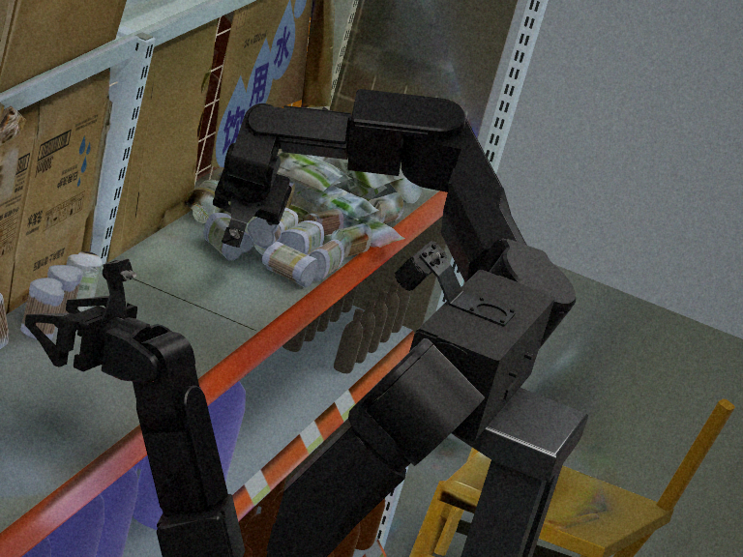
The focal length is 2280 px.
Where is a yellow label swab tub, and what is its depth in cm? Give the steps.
Pixel: (280, 252)
Edges: (278, 273), (290, 247)
Size in pixels = √((290 − 278)² + (273 − 247)²) = 29 px
Real size ≈ 4.7 cm
Depth = focal length × real size ÷ size in pixels = 2280 × 4.7 ÷ 29 = 369.5 cm
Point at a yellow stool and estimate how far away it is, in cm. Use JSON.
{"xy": [589, 531], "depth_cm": 450.2}
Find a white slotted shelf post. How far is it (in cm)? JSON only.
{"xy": [132, 75], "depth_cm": 335.5}
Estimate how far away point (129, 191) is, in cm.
350.8
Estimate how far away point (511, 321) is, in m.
2.922
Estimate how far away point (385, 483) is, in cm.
276.3
